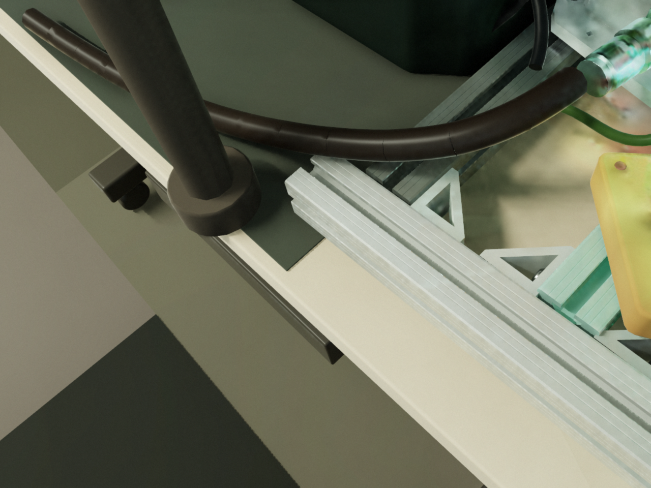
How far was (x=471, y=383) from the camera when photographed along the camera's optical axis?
35.6 cm

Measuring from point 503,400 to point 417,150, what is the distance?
147mm

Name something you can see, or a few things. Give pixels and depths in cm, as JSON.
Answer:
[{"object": "thick dark cord", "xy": [404, 147], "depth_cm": 35.4}]

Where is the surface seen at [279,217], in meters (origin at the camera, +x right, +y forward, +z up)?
(-0.031, 0.427, 0.018)

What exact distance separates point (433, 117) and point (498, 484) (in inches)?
8.74

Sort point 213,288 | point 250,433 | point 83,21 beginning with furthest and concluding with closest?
point 213,288 → point 250,433 → point 83,21

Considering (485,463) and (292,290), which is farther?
(292,290)

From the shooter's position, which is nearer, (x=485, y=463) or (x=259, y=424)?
(x=485, y=463)

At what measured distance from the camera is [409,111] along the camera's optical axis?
458mm

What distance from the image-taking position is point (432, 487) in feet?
3.405

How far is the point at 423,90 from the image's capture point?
46.6cm

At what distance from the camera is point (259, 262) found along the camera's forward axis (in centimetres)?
41.4

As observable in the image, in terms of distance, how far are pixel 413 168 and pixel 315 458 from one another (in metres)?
0.809

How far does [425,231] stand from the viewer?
36.5cm

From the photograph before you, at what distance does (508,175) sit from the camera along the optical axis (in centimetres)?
42.1

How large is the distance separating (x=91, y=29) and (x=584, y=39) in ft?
1.333

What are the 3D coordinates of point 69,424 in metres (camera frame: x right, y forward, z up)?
(-0.481, 1.184, -0.341)

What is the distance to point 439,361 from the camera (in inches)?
14.34
